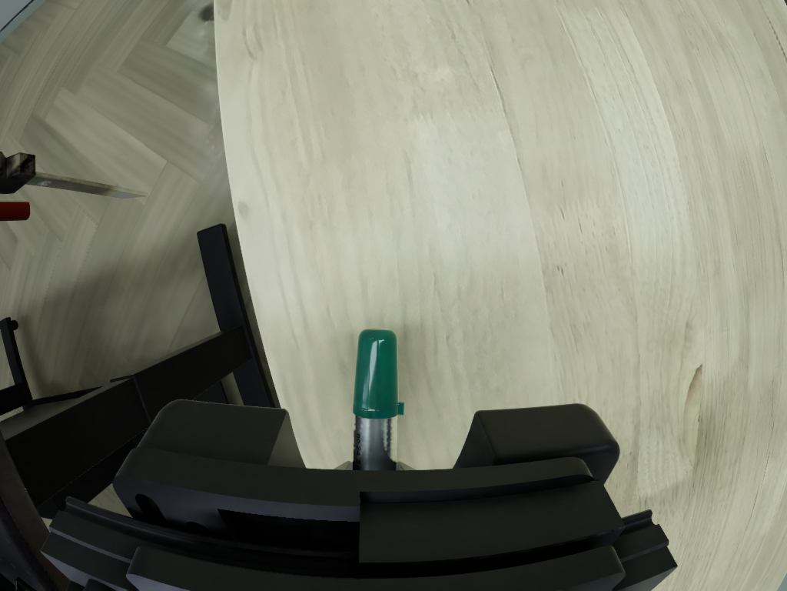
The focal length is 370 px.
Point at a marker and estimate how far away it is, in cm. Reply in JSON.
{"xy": [380, 437], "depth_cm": 13.4}
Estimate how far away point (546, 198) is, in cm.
16.3
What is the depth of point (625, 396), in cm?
17.1
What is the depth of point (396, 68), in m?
0.16
